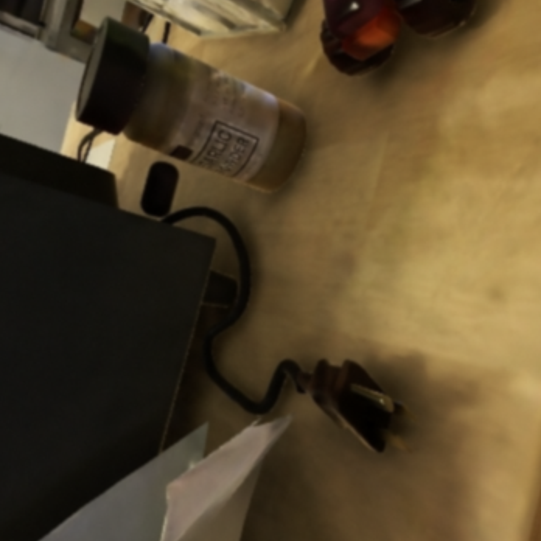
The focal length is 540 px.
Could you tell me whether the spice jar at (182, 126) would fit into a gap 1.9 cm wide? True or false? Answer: false
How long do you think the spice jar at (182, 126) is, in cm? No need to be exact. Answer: about 8 cm
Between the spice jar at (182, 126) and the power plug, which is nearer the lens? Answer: the power plug
